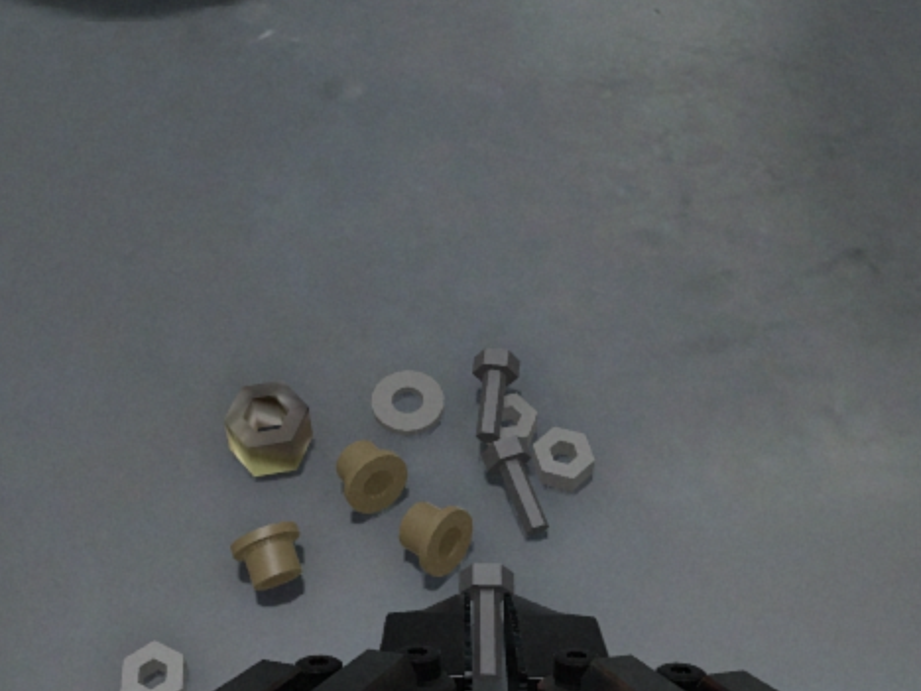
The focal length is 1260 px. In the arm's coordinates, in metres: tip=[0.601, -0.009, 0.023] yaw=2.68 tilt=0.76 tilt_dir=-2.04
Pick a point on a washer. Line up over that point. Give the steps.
Washer: pixel (428, 386)
Spot straight below the gripper: (485, 635)
Gap right in the picture: about -0.011 m
Gap up in the picture: about 0.056 m
Picture right, in the arm's axes = (cos(yaw), sin(yaw)) = (cos(2.68), sin(2.68)) = (-0.895, 0.445)
Picture up, in the arm's axes = (-sin(yaw), cos(yaw)) = (-0.445, -0.895)
Move = gap right * picture right + gap up * picture up = -0.011 * (-0.895, 0.445) + 0.056 * (-0.445, -0.895) = (-0.015, -0.055) m
New position = tip + move = (0.601, -0.009) + (-0.015, -0.055) = (0.586, -0.064) m
Length of the move = sqrt((-0.015)^2 + (-0.055)^2) = 0.057 m
Lined up before the move (within 0.02 m)? 0.057 >= 0.02, so no
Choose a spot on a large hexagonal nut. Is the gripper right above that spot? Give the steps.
Large hexagonal nut: pixel (282, 404)
Spot straight below the gripper: (485, 635)
Gap right in the picture: about -0.041 m
Gap up in the picture: about 0.045 m
Picture right, in the arm's axes = (cos(yaw), sin(yaw)) = (cos(2.68), sin(2.68)) = (-0.895, 0.445)
Picture up, in the arm's axes = (-sin(yaw), cos(yaw)) = (-0.445, -0.895)
Move = gap right * picture right + gap up * picture up = -0.041 * (-0.895, 0.445) + 0.045 * (-0.445, -0.895) = (0.017, -0.059) m
New position = tip + move = (0.601, -0.009) + (0.017, -0.059) = (0.618, -0.068) m
Length of the move = sqrt(0.017^2 + (-0.059)^2) = 0.061 m
Lined up (within 0.02 m)? 0.061 >= 0.02, so no
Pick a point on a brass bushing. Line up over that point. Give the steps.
Brass bushing: pixel (376, 487)
Spot straight below the gripper: (485, 635)
Gap right in the picture: about -0.021 m
Gap up in the picture: about 0.030 m
Picture right, in the arm's axes = (cos(yaw), sin(yaw)) = (cos(2.68), sin(2.68)) = (-0.895, 0.445)
Picture up, in the arm's axes = (-sin(yaw), cos(yaw)) = (-0.445, -0.895)
Move = gap right * picture right + gap up * picture up = -0.021 * (-0.895, 0.445) + 0.030 * (-0.445, -0.895) = (0.005, -0.036) m
New position = tip + move = (0.601, -0.009) + (0.005, -0.036) = (0.606, -0.045) m
Length of the move = sqrt(0.005^2 + (-0.036)^2) = 0.036 m
Lined up before the move (within 0.02 m)? 0.036 >= 0.02, so no
